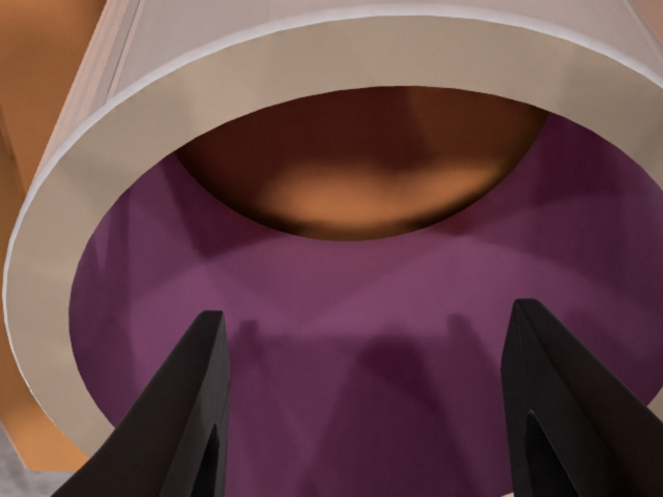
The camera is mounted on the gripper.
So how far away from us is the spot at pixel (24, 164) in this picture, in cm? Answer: 18.4 cm
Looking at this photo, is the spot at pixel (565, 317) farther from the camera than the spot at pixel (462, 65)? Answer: yes
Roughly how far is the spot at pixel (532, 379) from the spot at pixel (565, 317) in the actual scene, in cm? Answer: 5.5 cm
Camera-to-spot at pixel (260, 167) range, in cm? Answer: 18.7 cm
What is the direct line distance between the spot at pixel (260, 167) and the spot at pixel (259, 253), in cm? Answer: 2.0 cm
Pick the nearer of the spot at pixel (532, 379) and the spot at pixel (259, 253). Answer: the spot at pixel (532, 379)
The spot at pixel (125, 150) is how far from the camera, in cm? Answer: 9.1 cm
